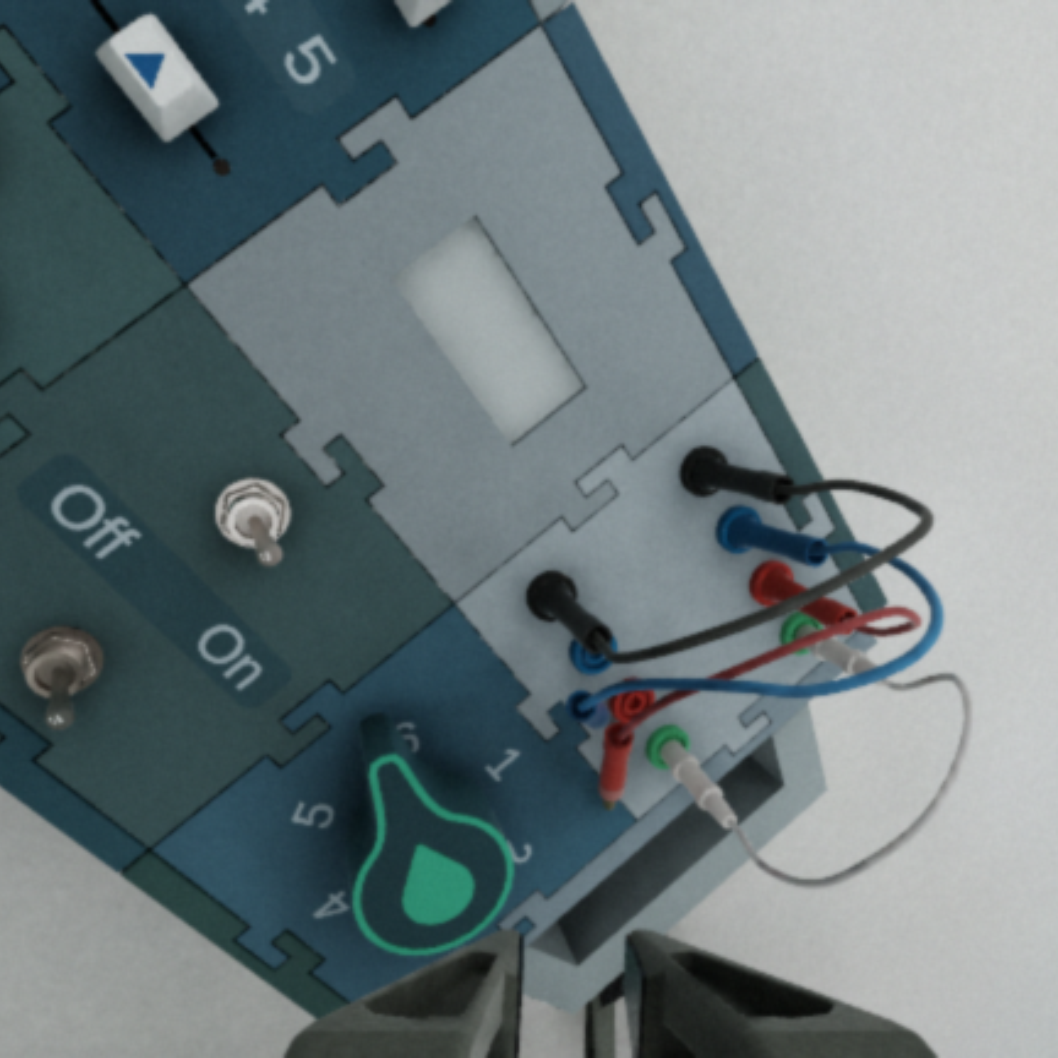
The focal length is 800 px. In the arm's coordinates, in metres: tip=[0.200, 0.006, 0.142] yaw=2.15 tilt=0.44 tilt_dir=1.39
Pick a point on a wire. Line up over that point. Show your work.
Wire: at (961, 750)
Where the gripper would land: (464, 731)
Gap right in the image: about 0.087 m
Gap up in the image: about 0.027 m (as if seen from straight overhead; perspective puts the point's pixel below the landing spot)
Image right, in the arm's axes = (cos(yaw), sin(yaw)) = (cos(2.15), sin(2.15)) = (-0.547, 0.837)
Image up, in the arm's axes = (-sin(yaw), cos(yaw)) = (-0.837, -0.547)
Move = gap right * image right + gap up * image up = 0.087 * (-0.547, 0.837) + 0.027 * (-0.837, -0.547) = (-0.070, 0.058) m
Target = tip + move = (0.200, 0.006) + (-0.070, 0.058) = (0.130, 0.064) m
Length of the move = sqrt((-0.070)^2 + 0.058^2) = 0.091 m
Lined up to begin with (within 0.02 m)? 0.091 >= 0.02, so no
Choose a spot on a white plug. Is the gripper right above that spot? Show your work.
White plug: at (704, 799)
Where the gripper would land: (464, 731)
Gap right in the image: about 0.062 m
Gap up in the image: about -0.018 m
Image right, in the arm's axes = (cos(yaw), sin(yaw)) = (cos(2.15), sin(2.15)) = (-0.547, 0.837)
Image up, in the arm's axes = (-sin(yaw), cos(yaw)) = (-0.837, -0.547)
Move = gap right * image right + gap up * image up = 0.062 * (-0.547, 0.837) + (-0.018) * (-0.837, -0.547) = (-0.019, 0.062) m
Target = tip + move = (0.200, 0.006) + (-0.019, 0.062) = (0.181, 0.068) m
Length of the move = sqrt((-0.019)^2 + 0.062^2) = 0.065 m
Lined up (within 0.02 m)? 0.065 >= 0.02, so no
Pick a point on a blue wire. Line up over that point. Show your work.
Blue wire: at (929, 591)
Where the gripper would land: (464, 731)
Gap right in the image: about 0.080 m
Gap up in the image: about 0.060 m
Image right, in the arm's axes = (cos(yaw), sin(yaw)) = (cos(2.15), sin(2.15)) = (-0.547, 0.837)
Image up, in the arm's axes = (-sin(yaw), cos(yaw)) = (-0.837, -0.547)
Move = gap right * image right + gap up * image up = 0.080 * (-0.547, 0.837) + 0.060 * (-0.837, -0.547) = (-0.094, 0.034) m
Target = tip + move = (0.200, 0.006) + (-0.094, 0.034) = (0.106, 0.040) m
Length of the move = sqrt((-0.094)^2 + 0.034^2) = 0.100 m
Lined up to begin with (within 0.02 m)? 0.100 >= 0.02, so no
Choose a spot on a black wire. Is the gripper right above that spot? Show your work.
Black wire: at (618, 657)
Where the gripper would land: (464, 731)
Gap right in the image: about 0.022 m
Gap up in the image: about 0.044 m
Image right, in the arm's axes = (cos(yaw), sin(yaw)) = (cos(2.15), sin(2.15)) = (-0.547, 0.837)
Image up, in the arm's axes = (-sin(yaw), cos(yaw)) = (-0.837, -0.547)
Move = gap right * image right + gap up * image up = 0.022 * (-0.547, 0.837) + 0.044 * (-0.837, -0.547) = (-0.049, -0.006) m
Target = tip + move = (0.200, 0.006) + (-0.049, -0.006) = (0.151, 0.000) m
Length of the move = sqrt((-0.049)^2 + (-0.006)^2) = 0.049 m
Lined up (within 0.02 m)? 0.049 >= 0.02, so no
